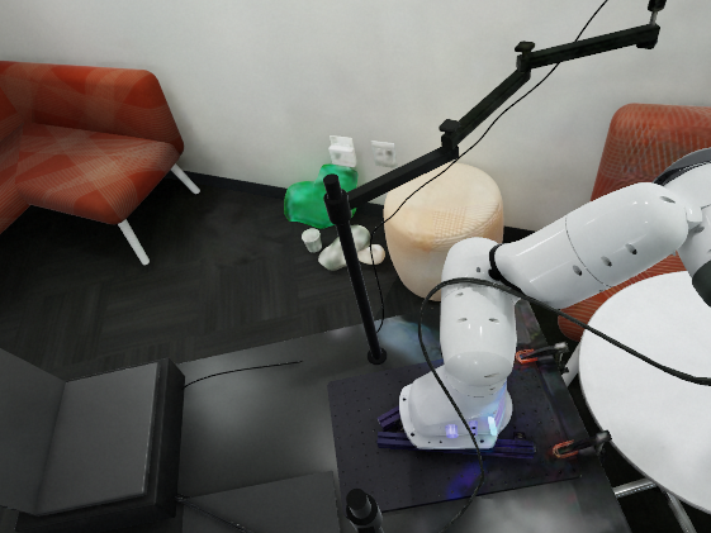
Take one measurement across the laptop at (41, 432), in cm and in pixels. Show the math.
Physical span ≈ 31.0 cm
Opposite edges: (30, 514), (49, 373)
Apparent span = √((49 - 30)² + (514 - 373)²) = 142 px
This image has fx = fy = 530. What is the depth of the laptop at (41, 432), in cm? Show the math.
Depth = focal length × physical span / apparent span = 530 × 31.0 / 142 = 115.7 cm
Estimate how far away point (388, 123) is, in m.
2.182
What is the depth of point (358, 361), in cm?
125.2
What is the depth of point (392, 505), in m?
1.019
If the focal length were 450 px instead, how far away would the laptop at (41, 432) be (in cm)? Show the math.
Depth = focal length × physical span / apparent span = 450 × 31.0 / 142 = 98.2 cm
